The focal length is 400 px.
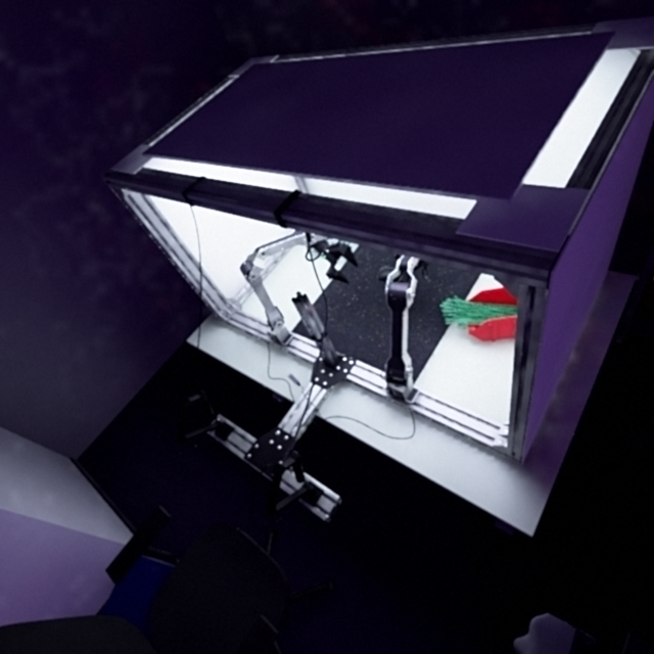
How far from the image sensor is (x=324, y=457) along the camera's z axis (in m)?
2.181

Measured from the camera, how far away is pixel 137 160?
1.350 meters

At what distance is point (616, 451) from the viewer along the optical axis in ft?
5.836

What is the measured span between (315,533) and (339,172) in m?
1.722

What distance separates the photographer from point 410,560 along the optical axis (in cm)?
176.9

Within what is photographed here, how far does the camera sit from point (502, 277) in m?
0.643

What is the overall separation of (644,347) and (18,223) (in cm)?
323.9

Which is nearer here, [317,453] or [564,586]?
[564,586]

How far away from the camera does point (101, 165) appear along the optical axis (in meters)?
2.287

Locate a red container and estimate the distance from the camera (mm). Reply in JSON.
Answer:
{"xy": [509, 325], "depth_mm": 1374}

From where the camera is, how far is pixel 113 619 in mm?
1367

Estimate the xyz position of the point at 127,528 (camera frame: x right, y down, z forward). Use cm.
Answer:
(-109.7, 110.8, 220.9)

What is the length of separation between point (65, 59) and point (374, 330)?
6.758 ft

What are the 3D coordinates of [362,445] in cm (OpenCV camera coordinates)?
(18.9, 63.3, 215.7)

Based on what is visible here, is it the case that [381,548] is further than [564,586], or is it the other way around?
[381,548]

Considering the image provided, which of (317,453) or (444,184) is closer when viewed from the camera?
(444,184)

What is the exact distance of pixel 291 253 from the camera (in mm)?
2124

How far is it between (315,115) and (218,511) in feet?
6.529
